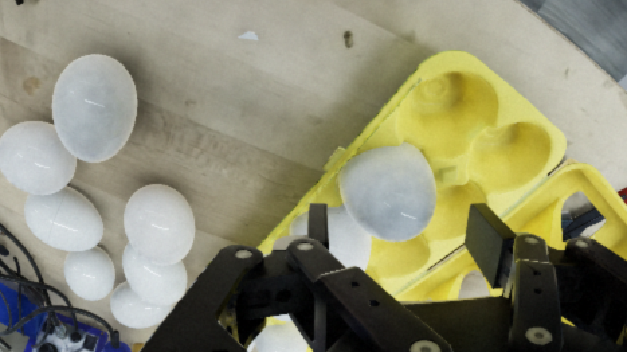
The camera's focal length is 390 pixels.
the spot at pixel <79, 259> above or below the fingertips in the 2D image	below
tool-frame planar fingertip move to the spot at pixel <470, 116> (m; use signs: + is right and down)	(+0.039, -0.043)
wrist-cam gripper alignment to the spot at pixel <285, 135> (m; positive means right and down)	(-0.053, -0.028)
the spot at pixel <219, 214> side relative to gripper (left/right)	left
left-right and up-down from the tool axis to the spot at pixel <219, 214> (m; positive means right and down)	(-0.103, +0.032)
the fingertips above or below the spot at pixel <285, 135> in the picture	below
